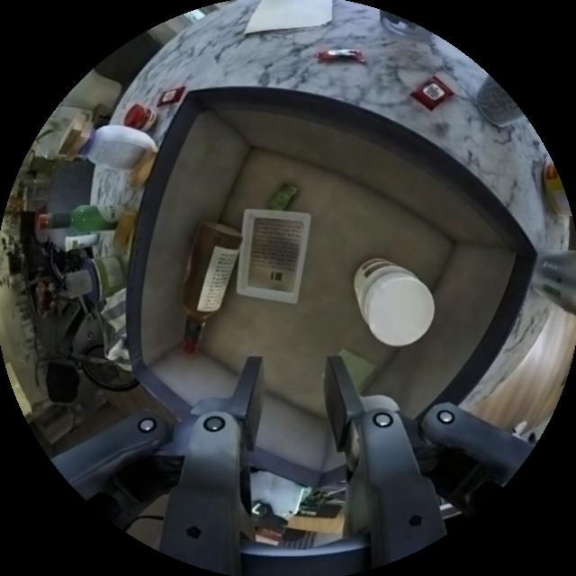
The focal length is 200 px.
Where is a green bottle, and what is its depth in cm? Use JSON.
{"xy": [105, 220], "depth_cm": 23.6}
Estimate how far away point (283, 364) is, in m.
0.254
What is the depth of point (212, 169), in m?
0.169
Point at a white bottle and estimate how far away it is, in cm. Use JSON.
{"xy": [124, 156], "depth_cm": 18.7}
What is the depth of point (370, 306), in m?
0.114
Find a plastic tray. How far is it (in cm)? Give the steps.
Location: (276, 235)
Endpoints: (265, 298), (278, 210)
Size in pixels = √((278 − 265)² + (298 − 210)²) = 89 px
Real size ≈ 9.6 cm
Distance from the camera = focal length × real size ÷ size in pixels = 200 × 9.6 ÷ 89 = 21.6 cm
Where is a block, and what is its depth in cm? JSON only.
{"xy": [121, 226], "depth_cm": 25.5}
